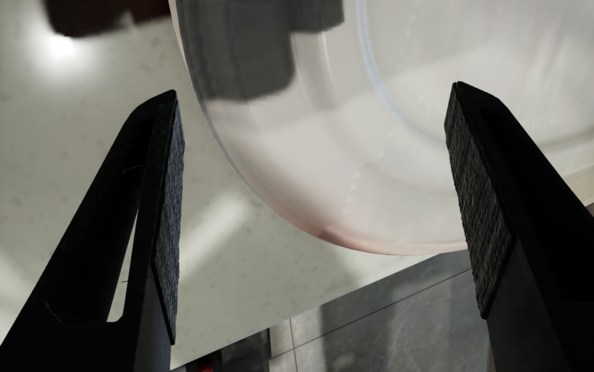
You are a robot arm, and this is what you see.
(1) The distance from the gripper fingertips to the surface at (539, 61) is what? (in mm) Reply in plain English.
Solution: About 97mm.
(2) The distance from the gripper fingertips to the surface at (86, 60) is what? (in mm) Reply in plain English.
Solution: About 87mm.
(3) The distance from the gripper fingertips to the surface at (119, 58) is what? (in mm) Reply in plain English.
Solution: About 85mm.
